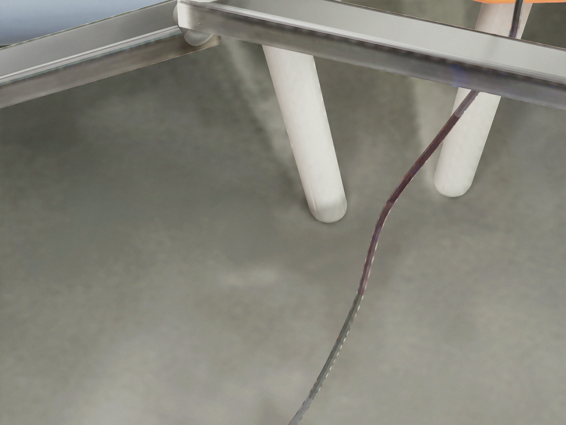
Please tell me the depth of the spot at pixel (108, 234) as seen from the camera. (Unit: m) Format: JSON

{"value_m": 2.28}

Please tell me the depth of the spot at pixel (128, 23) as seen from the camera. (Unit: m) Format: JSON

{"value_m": 1.03}

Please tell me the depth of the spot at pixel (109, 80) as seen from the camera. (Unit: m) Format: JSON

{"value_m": 2.39}

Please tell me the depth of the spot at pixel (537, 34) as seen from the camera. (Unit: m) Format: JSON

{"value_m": 2.42}

